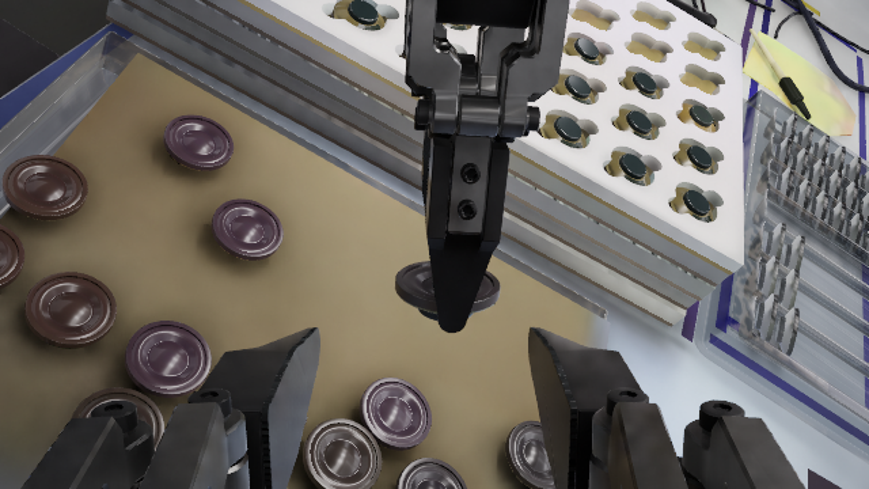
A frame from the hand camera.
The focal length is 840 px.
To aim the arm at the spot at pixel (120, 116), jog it 14.9 centimetres left and 3.1 centimetres up.
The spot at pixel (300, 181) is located 25.5 centimetres from the end effector's fingertips.
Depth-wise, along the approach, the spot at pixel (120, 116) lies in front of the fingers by 22.7 centimetres.
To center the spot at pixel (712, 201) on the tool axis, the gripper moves 18.0 centimetres right and 3.3 centimetres down.
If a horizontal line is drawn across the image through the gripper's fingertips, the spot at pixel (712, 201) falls above it.
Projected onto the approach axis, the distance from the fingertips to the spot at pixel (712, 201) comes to 34.9 centimetres.
